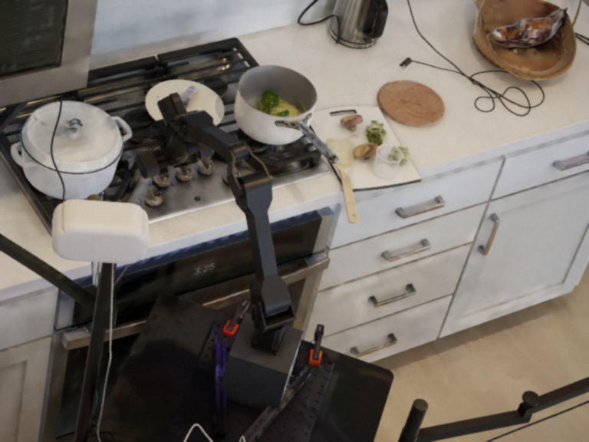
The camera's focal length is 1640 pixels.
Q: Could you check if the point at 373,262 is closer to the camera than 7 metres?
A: yes
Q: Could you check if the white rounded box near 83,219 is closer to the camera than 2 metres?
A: no
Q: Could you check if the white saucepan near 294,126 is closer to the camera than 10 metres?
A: yes
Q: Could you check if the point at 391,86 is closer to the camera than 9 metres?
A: yes
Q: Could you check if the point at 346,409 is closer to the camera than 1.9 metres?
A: no
